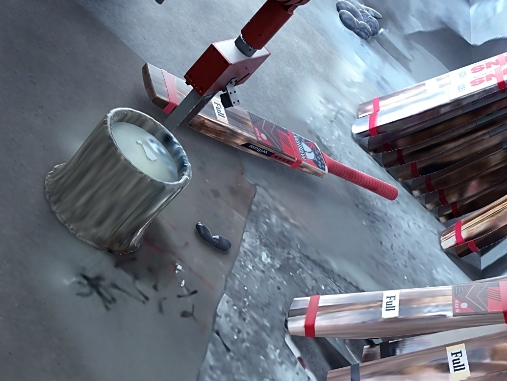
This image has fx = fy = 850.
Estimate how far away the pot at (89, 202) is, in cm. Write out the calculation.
Actual size ≈ 25.4 cm
Edge pixels: (70, 232), (170, 132)
Size in pixels = sqrt((170 - 70)^2 + (232 - 132)^2) = 141 px
Depth = focal length * actual size / size in pixels = 850 * 25.4 / 141 = 153.1 cm
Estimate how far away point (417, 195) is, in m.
2.661
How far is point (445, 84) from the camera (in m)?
2.654
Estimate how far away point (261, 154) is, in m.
2.065
